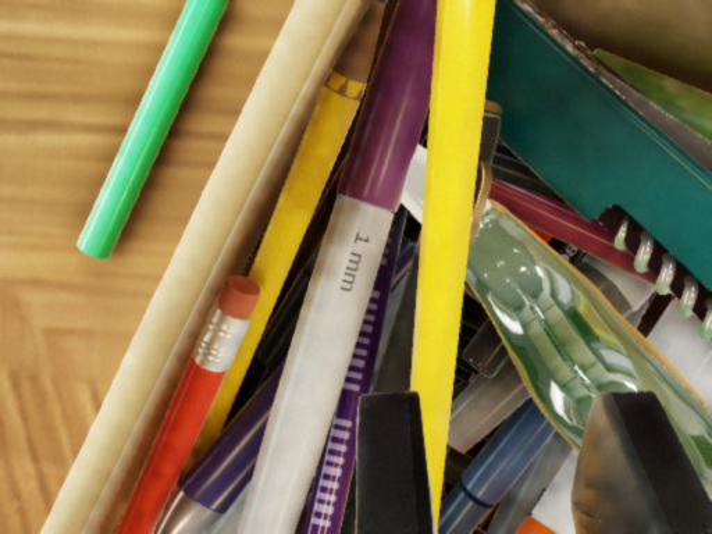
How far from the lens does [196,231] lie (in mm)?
86

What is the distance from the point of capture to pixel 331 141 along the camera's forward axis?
127mm

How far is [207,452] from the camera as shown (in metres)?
0.152

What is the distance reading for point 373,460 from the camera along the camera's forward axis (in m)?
0.078

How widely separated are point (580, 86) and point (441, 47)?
50 mm

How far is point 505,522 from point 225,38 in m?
0.137

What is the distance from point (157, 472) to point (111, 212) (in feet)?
0.226

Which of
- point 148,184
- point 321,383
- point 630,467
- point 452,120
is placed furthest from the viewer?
point 148,184

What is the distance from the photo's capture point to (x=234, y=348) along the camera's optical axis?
0.139 meters

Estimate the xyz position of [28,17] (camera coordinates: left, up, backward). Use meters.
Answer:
(0.082, 0.063, -0.183)

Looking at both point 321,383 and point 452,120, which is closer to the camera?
point 452,120

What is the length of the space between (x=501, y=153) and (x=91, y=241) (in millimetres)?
106

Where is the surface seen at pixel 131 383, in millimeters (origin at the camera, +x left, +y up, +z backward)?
(28, -14, -90)

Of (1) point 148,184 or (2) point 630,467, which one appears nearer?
(2) point 630,467

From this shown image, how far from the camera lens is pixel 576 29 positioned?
0.160 metres

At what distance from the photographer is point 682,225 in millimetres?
129

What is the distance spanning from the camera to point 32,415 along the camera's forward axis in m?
0.209
